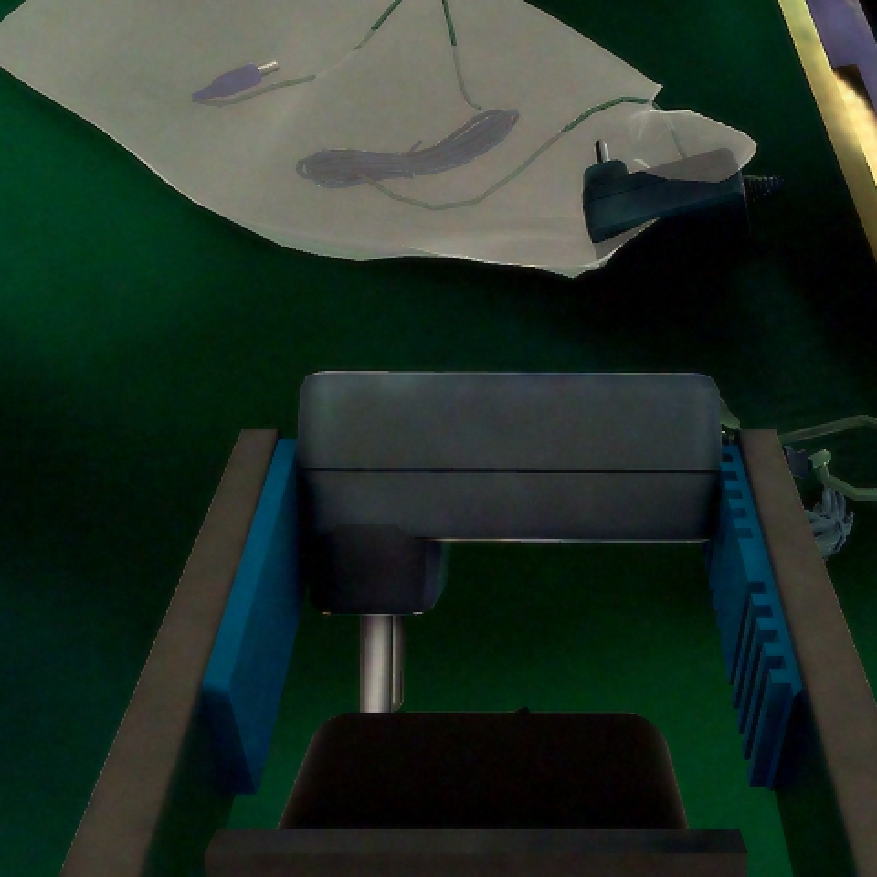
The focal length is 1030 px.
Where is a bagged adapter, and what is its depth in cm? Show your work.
Pixel: (516, 119)
Edges: (54, 101), (754, 154)
Size in pixels = sqrt((754 - 54)^2 + (154 - 101)^2) = 702 px
Physical size: about 29.5 cm
Distance from the camera = focal length * physical size / size in pixels = 1030 * 29.5 / 702 = 43.3 cm
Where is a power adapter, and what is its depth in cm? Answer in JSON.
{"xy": [463, 452], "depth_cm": 14.6}
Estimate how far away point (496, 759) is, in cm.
6.3
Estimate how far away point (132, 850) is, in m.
0.099
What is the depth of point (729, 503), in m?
0.141
